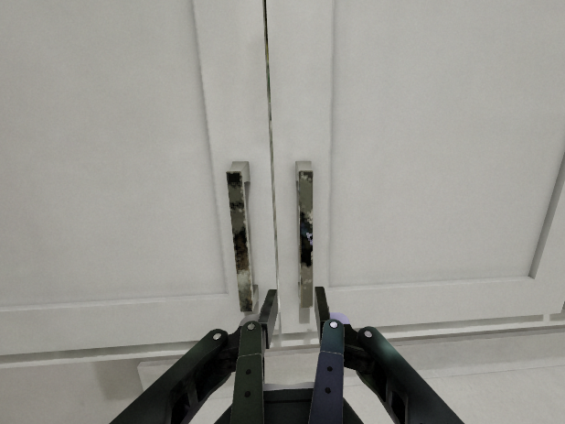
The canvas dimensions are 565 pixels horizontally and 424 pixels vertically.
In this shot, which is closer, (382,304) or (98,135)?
(98,135)

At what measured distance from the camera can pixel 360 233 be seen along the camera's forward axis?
0.23 meters

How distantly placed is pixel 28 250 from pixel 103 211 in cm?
8.9

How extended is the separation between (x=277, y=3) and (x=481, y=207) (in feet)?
0.95

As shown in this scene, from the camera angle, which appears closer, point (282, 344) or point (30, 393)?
point (282, 344)

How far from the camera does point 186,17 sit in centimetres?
18.9

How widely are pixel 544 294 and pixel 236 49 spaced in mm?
457

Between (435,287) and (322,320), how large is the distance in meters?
0.20

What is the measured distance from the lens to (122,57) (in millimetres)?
199

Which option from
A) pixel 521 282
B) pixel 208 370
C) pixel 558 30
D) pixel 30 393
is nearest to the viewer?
pixel 208 370

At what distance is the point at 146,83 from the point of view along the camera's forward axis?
0.20 m

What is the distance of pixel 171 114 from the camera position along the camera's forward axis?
0.21 metres

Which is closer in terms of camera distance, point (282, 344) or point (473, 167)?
point (473, 167)

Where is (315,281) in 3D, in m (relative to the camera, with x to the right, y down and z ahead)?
(0.043, 0.082, 0.234)

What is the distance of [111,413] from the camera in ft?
2.39

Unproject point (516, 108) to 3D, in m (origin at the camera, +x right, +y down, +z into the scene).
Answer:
(0.247, -0.107, 0.188)

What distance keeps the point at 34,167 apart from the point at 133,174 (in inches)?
3.35

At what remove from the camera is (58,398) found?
718mm

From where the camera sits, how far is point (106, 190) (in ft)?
0.74

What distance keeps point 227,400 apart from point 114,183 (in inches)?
30.42

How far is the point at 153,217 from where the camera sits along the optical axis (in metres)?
0.23

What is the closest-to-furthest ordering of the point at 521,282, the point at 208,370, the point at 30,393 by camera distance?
1. the point at 208,370
2. the point at 521,282
3. the point at 30,393

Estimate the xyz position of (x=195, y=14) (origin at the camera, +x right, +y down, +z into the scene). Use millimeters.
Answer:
(-66, -159, 182)
